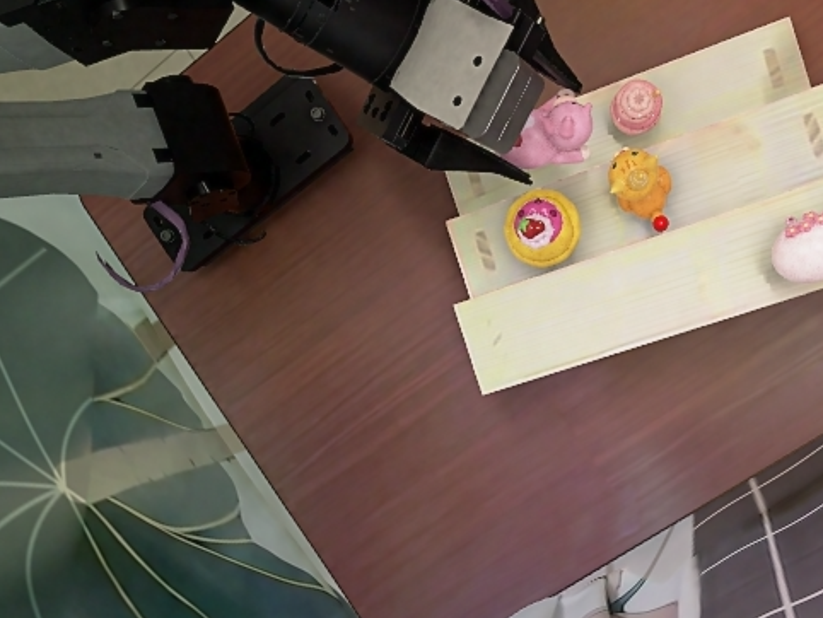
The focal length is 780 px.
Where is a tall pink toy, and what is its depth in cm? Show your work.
Position in the image: (630, 103)
Edges: (624, 132), (649, 82)
Size in pixels = √((649 - 624)² + (132 - 82)²) = 56 px
True size ≈ 4.0 cm
Depth = focal length · true size / size in pixels = 780 · 4.0 / 56 = 55.7 cm
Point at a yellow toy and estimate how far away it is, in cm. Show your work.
Position in the image: (533, 241)
Edges: (542, 189), (542, 267)
Size in pixels = 267 - 189 = 78 px
True size ≈ 5.5 cm
Depth = focal length · true size / size in pixels = 780 · 5.5 / 78 = 55.0 cm
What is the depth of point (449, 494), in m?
0.727
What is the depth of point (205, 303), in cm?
74.8
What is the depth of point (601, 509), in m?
0.705
